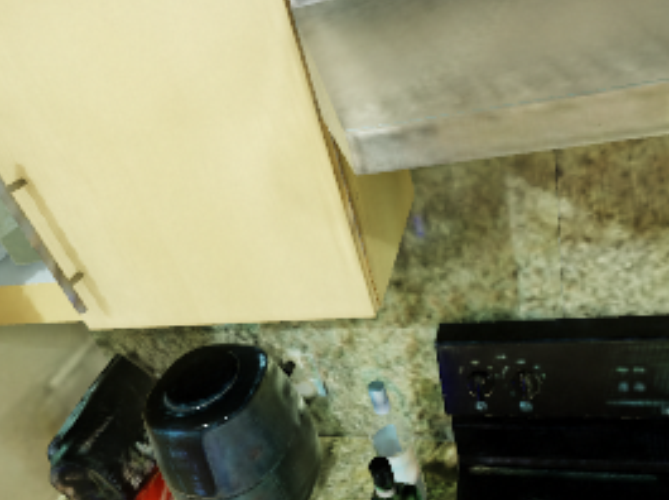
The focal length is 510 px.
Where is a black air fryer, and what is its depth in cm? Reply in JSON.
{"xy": [198, 428], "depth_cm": 85.4}
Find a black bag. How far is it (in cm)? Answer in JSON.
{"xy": [114, 488], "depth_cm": 100.7}
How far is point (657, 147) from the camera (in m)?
0.689
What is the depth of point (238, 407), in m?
0.875
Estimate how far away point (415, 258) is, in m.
0.869
